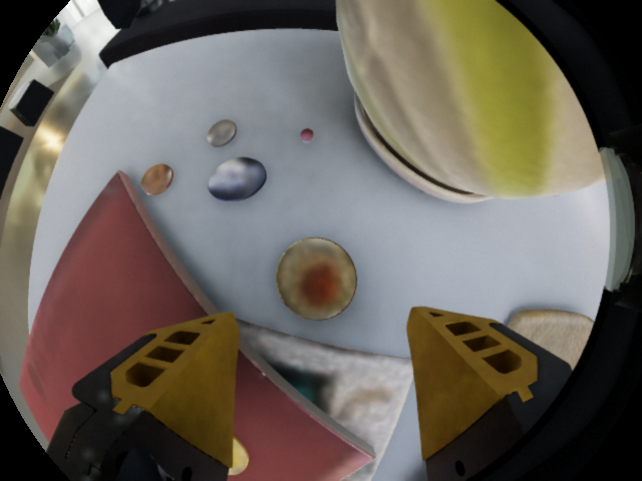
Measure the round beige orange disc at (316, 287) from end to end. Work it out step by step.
Actual span ~ 4.6 cm
Edges: (316, 237), (316, 320)
Apparent span = 320 - 237 = 83 px
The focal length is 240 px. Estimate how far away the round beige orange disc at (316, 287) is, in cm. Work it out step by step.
Distance from the camera = focal length * actual span / apparent span = 240 * 4.6 / 83 = 13.3 cm
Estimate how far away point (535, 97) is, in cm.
3.3
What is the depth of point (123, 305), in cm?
11.1
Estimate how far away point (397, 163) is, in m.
0.130
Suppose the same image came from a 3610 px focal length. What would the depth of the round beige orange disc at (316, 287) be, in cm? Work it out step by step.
Distance from the camera = focal length * actual span / apparent span = 3610 * 4.6 / 83 = 200.1 cm
